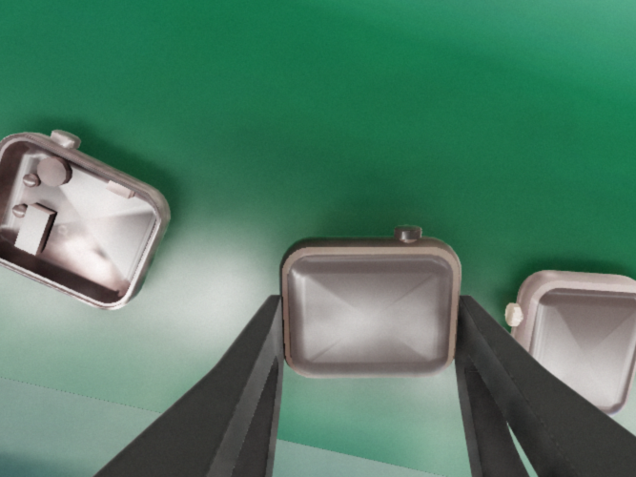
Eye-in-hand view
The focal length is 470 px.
Q: Which sits further from the lens, the point at (240, 419) or the point at (30, 409)? Reply in plain English.
A: I think the point at (30, 409).
Q: Quick one: depth of the point at (88, 272)? Reply in plain English.
A: 140 millimetres, roughly.
Q: The point at (336, 299) is how far from the camera? Reply in plain English.
A: Looks like 113 millimetres.
Q: Give the depth of the point at (527, 279) relative to the camera. Reply in plain English.
A: Somewhere near 134 millimetres.
Q: For this image, determine the depth of the point at (278, 469). Reply in plain English.
A: About 156 millimetres from the camera.
